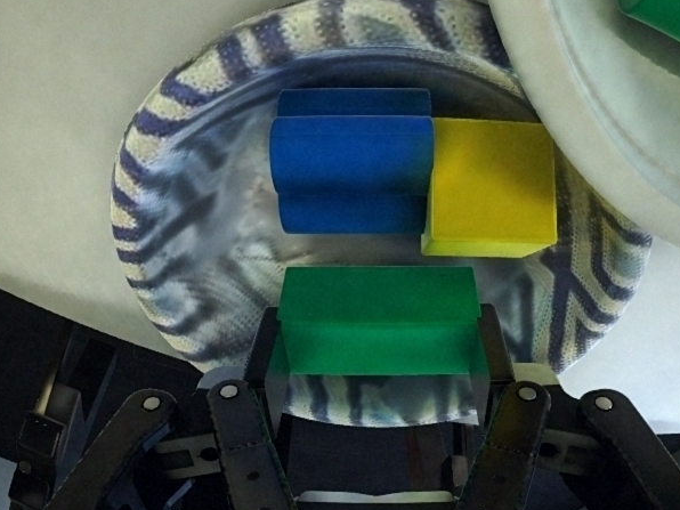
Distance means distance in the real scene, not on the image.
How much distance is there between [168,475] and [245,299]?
73mm

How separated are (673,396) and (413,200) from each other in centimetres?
22.3

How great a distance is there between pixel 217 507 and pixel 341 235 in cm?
25.4

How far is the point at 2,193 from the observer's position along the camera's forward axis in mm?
169

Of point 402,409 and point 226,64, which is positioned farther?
point 402,409

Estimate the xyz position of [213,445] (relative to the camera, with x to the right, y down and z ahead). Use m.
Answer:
(-0.031, 0.045, 0.116)

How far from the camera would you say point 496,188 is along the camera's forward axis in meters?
0.113

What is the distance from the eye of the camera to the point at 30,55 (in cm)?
13.1

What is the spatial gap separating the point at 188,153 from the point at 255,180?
33mm

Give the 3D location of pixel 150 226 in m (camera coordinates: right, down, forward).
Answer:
(-0.051, -0.008, 0.132)

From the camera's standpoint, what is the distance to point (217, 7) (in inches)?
4.81

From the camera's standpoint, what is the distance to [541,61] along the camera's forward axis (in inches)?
2.68

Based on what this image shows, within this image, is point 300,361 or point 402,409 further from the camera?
point 402,409

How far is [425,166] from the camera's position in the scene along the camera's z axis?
11.4 cm

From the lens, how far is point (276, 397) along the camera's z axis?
13.9 centimetres

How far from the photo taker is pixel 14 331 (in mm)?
1536

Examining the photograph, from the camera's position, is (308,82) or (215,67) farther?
(308,82)
